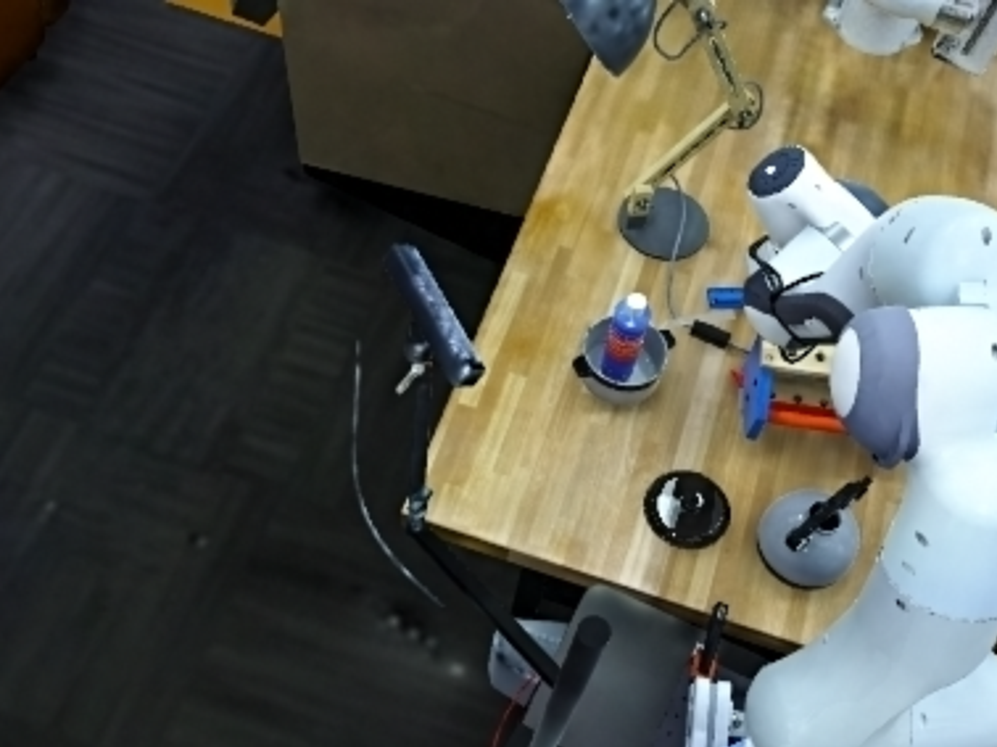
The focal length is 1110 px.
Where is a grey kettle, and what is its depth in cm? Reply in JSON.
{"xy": [792, 537], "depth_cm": 142.8}
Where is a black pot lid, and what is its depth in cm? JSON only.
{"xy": [681, 510], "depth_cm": 154.4}
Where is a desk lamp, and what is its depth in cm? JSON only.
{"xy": [607, 38], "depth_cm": 137.1}
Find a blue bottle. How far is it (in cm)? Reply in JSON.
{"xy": [623, 328], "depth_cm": 153.4}
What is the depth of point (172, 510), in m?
2.306
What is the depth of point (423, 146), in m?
2.433
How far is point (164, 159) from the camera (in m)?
2.726
